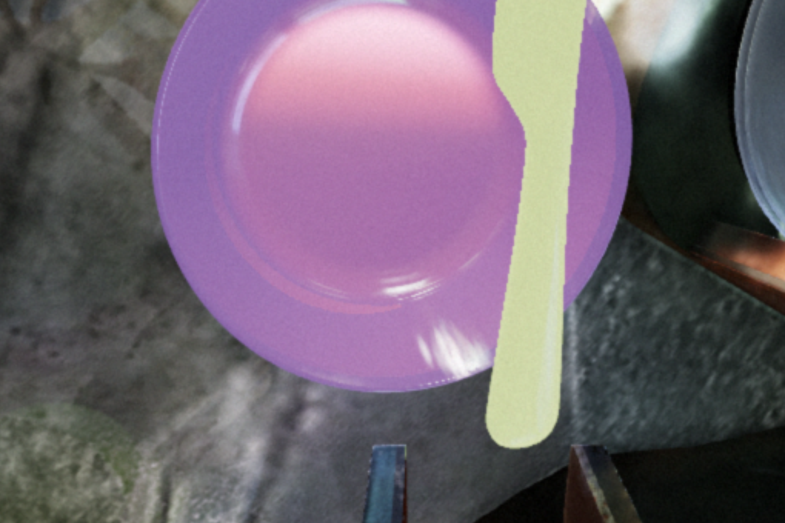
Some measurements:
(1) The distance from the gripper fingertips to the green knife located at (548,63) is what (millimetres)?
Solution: 97
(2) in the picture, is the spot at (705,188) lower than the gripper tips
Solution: no
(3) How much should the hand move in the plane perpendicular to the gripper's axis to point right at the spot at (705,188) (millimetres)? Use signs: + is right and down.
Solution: (88, -44)
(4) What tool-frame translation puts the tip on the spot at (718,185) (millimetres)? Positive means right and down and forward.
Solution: (93, -45, 105)
